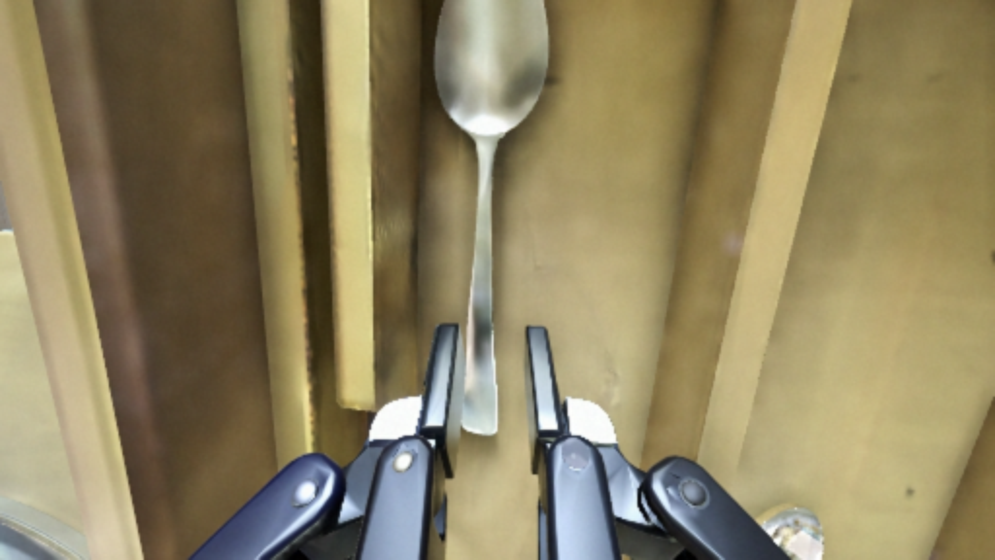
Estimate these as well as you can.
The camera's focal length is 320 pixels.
[request] Could you work out how far sideways the hand has to go to line up with the surface at (539, 26) in centimetres?
[reply] Something like 1.4 cm right.
[request] remaining end effector advance to the surface at (311, 226) in centimetres?
[reply] 0.5 cm or so.
[request] What's the remaining forward stroke to the surface at (512, 123) in centimetres?
[reply] Something like 3.0 cm.
[request] would 8 cm of forward travel leave the gripper short of the silver spoon at (492, 59)
Return a boolean.
[reply] false
[request] How should I move, left or right, to get my gripper in line with the surface at (311, 226)?
[reply] The answer is left.
